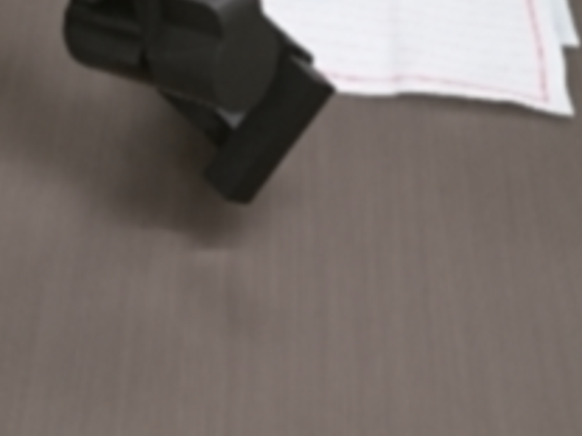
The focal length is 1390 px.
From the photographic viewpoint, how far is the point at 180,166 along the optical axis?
91.6 centimetres

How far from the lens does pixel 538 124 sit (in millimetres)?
1015

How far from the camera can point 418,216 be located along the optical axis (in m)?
0.92

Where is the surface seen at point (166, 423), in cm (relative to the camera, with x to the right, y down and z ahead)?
(-6.9, 11.4, 76.6)

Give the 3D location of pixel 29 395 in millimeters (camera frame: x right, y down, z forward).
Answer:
(-145, 99, 762)

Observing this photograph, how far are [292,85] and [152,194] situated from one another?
0.14m

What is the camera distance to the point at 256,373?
2.633 feet

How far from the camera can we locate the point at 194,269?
852mm

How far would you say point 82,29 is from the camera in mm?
795

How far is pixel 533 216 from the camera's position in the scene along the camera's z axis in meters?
0.94

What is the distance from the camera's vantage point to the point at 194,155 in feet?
3.04
